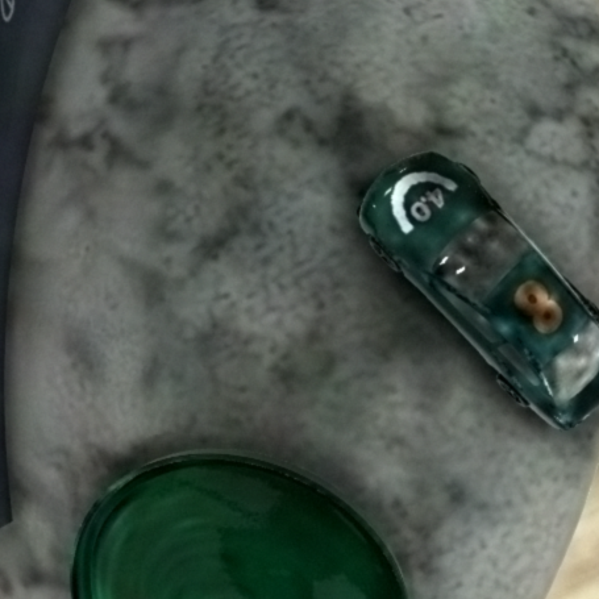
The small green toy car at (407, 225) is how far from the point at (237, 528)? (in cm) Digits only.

7.8

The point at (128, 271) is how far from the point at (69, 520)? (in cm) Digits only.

6.9

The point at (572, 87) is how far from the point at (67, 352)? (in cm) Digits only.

15.1

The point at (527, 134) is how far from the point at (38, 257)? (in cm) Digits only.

13.2

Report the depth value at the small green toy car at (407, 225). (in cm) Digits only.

9.8

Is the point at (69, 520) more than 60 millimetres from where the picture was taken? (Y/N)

Y.

